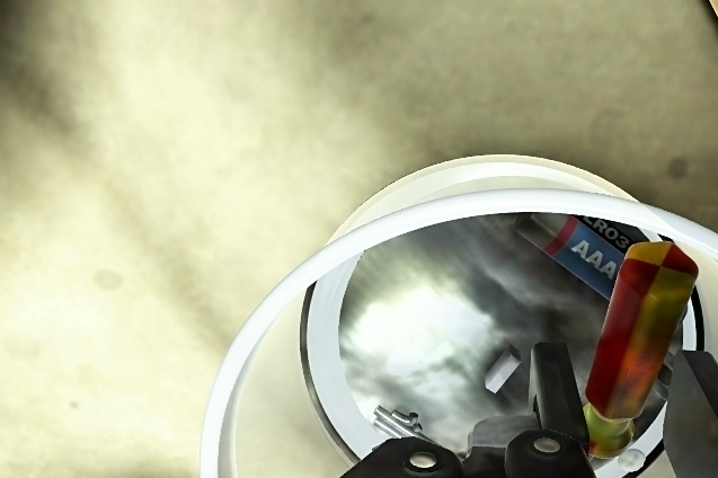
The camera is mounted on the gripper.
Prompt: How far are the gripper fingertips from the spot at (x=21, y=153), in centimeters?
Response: 15.0 cm

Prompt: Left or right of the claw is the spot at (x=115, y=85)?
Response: left

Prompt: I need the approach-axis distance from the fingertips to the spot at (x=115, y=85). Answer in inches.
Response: 1.5 in

